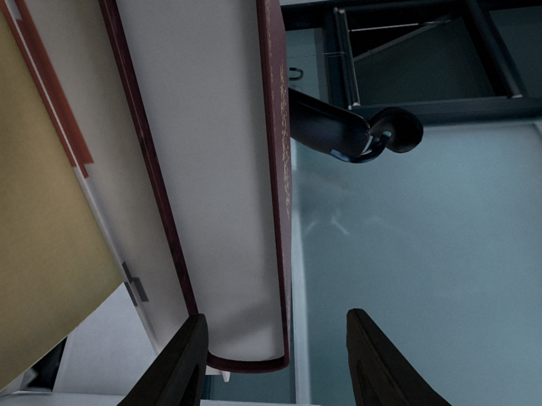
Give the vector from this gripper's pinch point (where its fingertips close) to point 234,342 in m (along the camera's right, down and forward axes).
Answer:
(-0.019, 0.023, 0.029)

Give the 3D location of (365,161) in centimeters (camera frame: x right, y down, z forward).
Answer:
(29.3, -12.9, 83.5)

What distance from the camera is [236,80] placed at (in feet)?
0.25

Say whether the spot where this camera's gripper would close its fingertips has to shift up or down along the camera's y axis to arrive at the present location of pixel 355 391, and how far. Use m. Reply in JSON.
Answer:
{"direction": "down", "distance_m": 0.019}

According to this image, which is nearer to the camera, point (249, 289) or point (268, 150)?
point (268, 150)

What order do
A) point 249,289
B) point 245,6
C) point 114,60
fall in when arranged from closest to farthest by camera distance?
1. point 245,6
2. point 114,60
3. point 249,289

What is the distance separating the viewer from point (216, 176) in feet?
0.30

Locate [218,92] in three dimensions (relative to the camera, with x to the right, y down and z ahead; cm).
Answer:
(-1.5, -3.2, 7.9)

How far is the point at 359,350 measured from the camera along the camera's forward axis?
0.08 metres

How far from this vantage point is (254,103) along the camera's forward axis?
79mm

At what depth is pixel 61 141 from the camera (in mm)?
101

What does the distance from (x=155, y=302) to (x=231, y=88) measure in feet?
0.39

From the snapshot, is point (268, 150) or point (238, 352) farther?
point (238, 352)

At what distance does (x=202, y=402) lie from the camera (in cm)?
68.3

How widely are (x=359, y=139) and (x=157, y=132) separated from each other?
26.76 inches

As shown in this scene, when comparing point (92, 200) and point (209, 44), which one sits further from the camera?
point (92, 200)

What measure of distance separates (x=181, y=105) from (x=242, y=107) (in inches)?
0.72

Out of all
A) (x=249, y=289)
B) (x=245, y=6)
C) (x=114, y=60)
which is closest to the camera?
(x=245, y=6)

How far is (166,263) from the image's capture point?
131 mm

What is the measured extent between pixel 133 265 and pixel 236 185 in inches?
3.08

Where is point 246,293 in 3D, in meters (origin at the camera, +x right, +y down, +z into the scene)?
(-0.010, 0.038, 0.113)

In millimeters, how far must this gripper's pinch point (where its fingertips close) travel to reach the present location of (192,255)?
41

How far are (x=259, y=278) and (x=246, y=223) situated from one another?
2.6 centimetres

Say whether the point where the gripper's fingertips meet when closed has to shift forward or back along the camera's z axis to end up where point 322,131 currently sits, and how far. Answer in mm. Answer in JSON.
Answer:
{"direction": "forward", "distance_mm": 625}

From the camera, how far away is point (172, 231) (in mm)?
98

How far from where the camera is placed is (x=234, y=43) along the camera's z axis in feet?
0.24

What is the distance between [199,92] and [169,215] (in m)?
0.04
